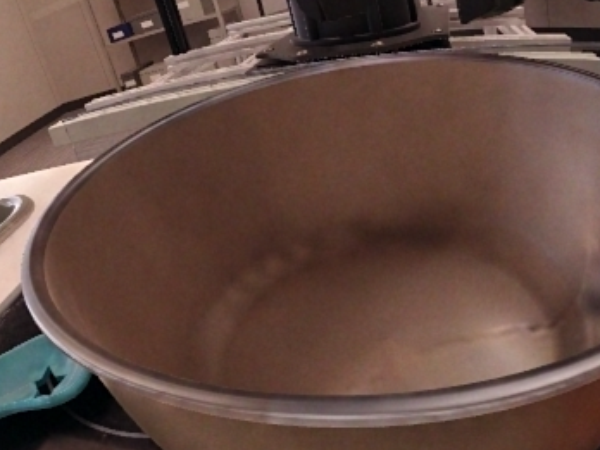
Could you estimate how far the spot at pixel <245, 275> is from the camera (centimetres)? 13.1 cm
does the spot at pixel <330, 152> sit closer to the lens than the spot at pixel <519, 237> does no
How far off is the metal container located at <331, 243> from whoever took this picture (centimetres)? 14.0 cm
Could you tell me how far apart the metal container located at <331, 243> and the spot at pixel <338, 212> really are (centimetres)? 0.9 cm
I want to know how far the spot at pixel <519, 237> is from the spot at pixel <528, 245>. Report lengths in centimetres. 0.4 cm
depth of the spot at pixel <338, 212>
Report lengths in centimetres. 14.3 cm
Give the depth of the spot at pixel <528, 245> relative to the camera. Report lengths in centimetres. 11.8 cm
Estimate how far from the lens the spot at pixel <192, 211> is. Report lengths in centimetres. 12.5 cm
